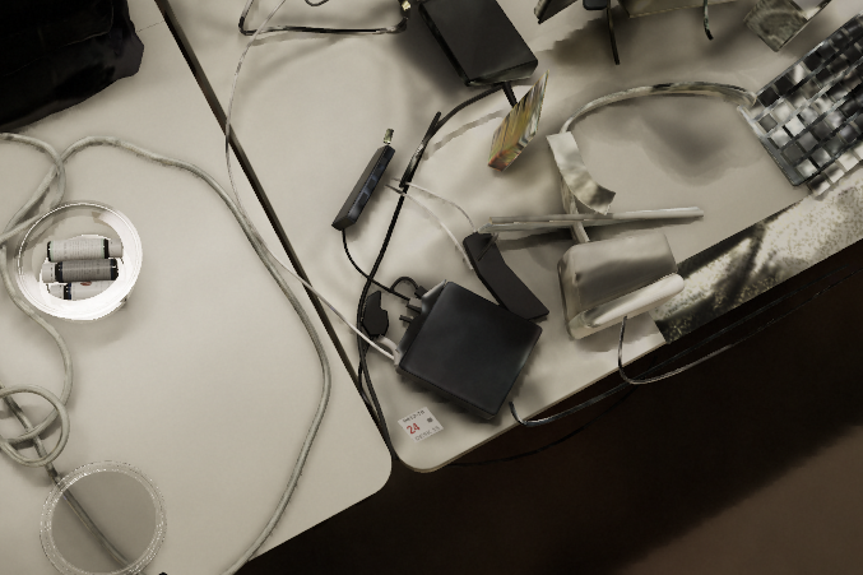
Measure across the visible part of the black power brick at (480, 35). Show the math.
True size ≈ 8.6 cm
Edge pixels: (447, 58), (508, 17)
Size in the image = √((508 − 447)² + (58 − 17)²) = 73 px
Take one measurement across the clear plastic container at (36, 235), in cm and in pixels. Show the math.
True size ≈ 12.6 cm
Edge pixels: (19, 240), (136, 279)
Size in the image = √((136 − 19)² + (279 − 240)²) = 123 px
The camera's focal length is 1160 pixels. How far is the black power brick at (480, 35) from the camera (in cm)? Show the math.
Depth = focal length × true size / size in the image = 1160 × 8.6 / 73 = 136.7 cm
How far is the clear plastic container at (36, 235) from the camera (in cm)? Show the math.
Depth = focal length × true size / size in the image = 1160 × 12.6 / 123 = 118.8 cm
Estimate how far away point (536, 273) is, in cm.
132.7
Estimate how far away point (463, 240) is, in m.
1.32
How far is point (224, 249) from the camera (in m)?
1.29
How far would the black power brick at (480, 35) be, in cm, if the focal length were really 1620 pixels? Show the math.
Depth = focal length × true size / size in the image = 1620 × 8.6 / 73 = 190.8 cm
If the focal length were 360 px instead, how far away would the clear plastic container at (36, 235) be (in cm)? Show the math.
Depth = focal length × true size / size in the image = 360 × 12.6 / 123 = 36.9 cm
